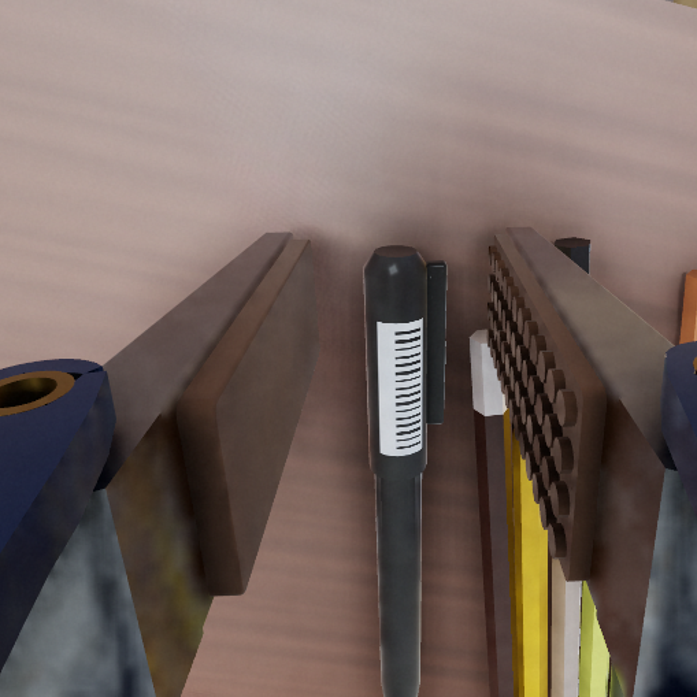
<question>How far are the gripper fingertips from the black pen at (403, 525)? No need to be exact. Tell me briefly.</question>
<answer>Approximately 0.05 m.</answer>
<question>From the tips of the fingers, how far is it to the dark brown coloured pencil at (497, 507)? No need to be exact. Tell me briefly.</question>
<answer>Around 0.06 m to the dark brown coloured pencil at (497, 507).</answer>
<question>i need the depth for pixel (393, 260)
No need to be exact. Tell me briefly.</question>
<answer>Around 0.11 m.</answer>
